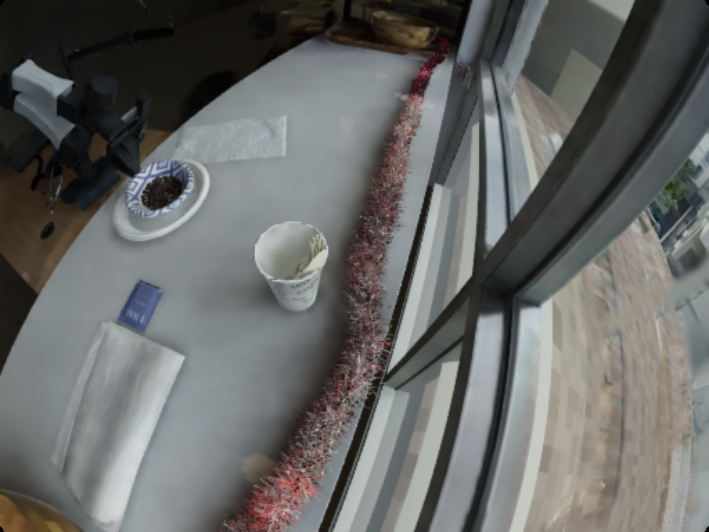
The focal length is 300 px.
| viewer distance to the blue packet at (143, 299) | 40.3 cm |
| the red tinsel garland at (384, 198) camera range | 49.7 cm |
| the folded white napkin at (96, 468) camera depth | 23.6 cm |
| foreground pick, the white paper towel at (267, 135) vs the wooden bowl at (387, 29) | the white paper towel |
| 3D distance between the wooden bowl at (387, 29) and the red tinsel garland at (384, 198) | 107.6 cm |
| depth difference (the wooden tray at (337, 33) farther than point (162, 342)) | 78.6 cm |
| viewer distance to the patterned paper bowl at (175, 165) | 52.5 cm |
| point (352, 119) distance to camera | 71.9 cm |
